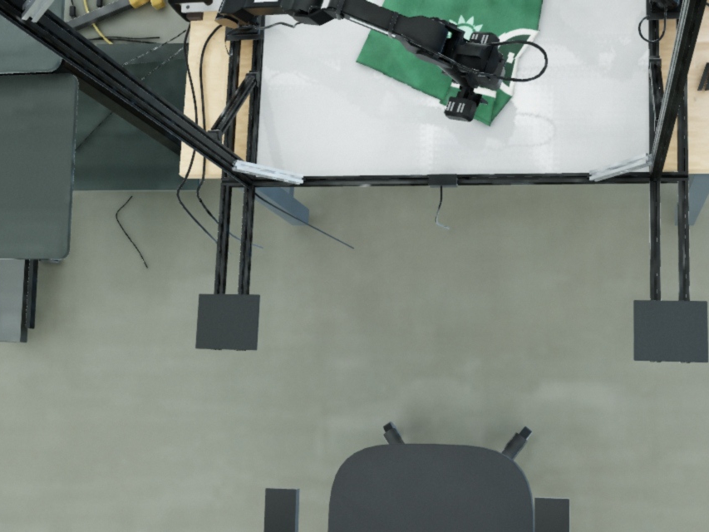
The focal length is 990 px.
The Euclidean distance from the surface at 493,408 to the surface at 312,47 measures 1.14 m.
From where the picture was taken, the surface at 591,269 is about 2.77 m away.
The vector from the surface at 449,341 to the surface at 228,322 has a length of 0.87 m.
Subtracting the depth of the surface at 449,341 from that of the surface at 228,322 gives -0.68 m.
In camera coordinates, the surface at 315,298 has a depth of 2.94 m.
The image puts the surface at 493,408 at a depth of 2.77 m.
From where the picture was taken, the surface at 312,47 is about 2.23 m away.
